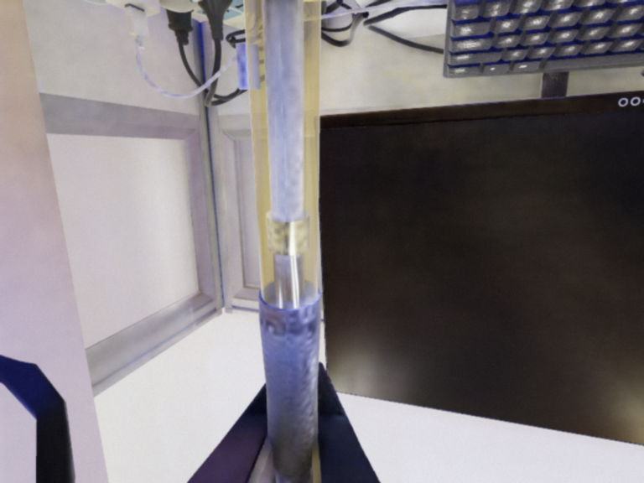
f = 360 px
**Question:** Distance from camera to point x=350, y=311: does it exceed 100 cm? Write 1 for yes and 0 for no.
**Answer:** 0

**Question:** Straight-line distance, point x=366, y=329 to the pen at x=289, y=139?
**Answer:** 37.8 cm

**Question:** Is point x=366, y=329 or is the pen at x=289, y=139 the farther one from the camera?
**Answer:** point x=366, y=329

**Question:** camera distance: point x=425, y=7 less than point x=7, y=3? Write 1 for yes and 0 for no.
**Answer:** 0

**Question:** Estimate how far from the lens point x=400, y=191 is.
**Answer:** 35.7 cm

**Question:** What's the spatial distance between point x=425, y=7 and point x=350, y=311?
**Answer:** 29.4 cm

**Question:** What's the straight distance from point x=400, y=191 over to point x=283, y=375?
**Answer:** 31.3 cm

